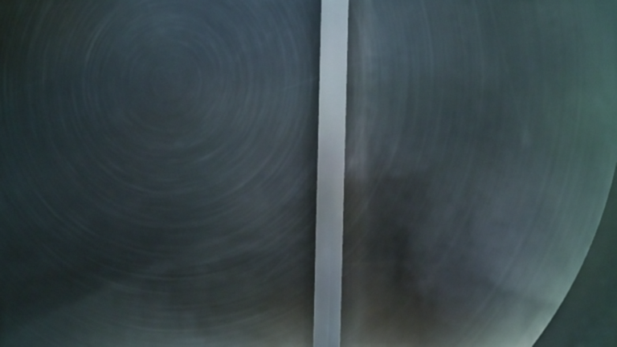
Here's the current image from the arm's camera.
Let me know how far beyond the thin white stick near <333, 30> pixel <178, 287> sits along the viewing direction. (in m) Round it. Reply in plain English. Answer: It's 0.03 metres deeper.
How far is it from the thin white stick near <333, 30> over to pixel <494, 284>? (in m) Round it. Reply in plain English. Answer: 0.06 metres or so.
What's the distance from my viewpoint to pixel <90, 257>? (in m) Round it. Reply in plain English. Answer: It's 0.14 metres away.
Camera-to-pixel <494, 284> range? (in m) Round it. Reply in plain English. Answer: It's about 0.12 metres away.
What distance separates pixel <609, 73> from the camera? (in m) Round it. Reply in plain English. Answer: Estimated at 0.12 metres.
